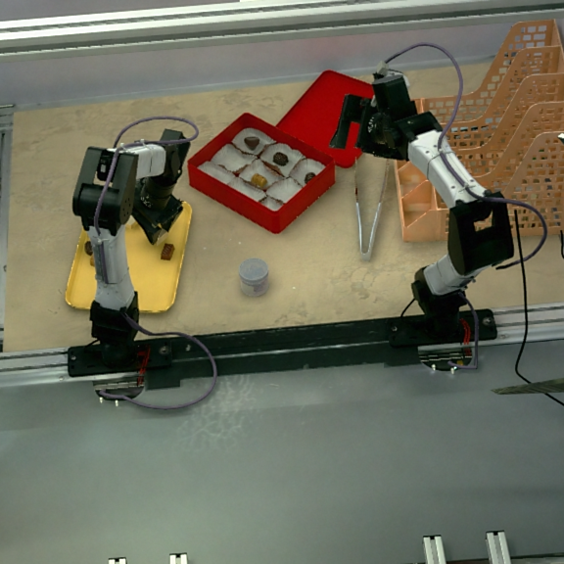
**Question:** Report the depth value at the red box at (245, 208). Reply in plain English.
**Answer:** It's 305 cm away.

**Question:** 21 cm of clearance, enough for the red box at (245, 208)? Yes or no?
**Answer:** No

